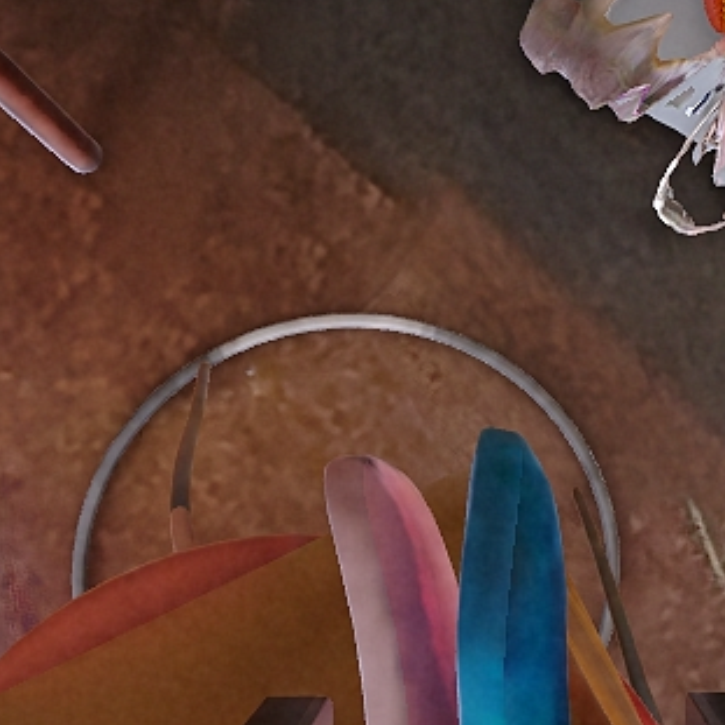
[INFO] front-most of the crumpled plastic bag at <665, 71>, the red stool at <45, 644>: red stool
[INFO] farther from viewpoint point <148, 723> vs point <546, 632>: point <148, 723>
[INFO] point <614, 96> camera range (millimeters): 761
